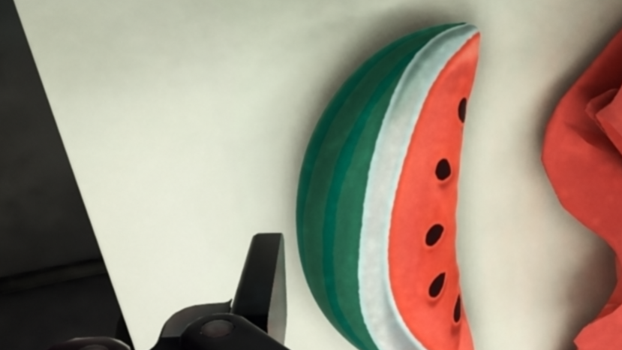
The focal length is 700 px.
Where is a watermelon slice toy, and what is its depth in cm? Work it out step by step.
Position in the image: (418, 102)
Edges: (296, 196), (457, 199)
Size in pixels = √((457 − 296)² + (199 − 196)²) = 161 px
Actual size ≈ 5.4 cm
Distance from the camera = focal length × actual size / size in pixels = 700 × 5.4 / 161 = 23.5 cm
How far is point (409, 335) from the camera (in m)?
0.23
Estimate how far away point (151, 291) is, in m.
0.27
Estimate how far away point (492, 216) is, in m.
0.27
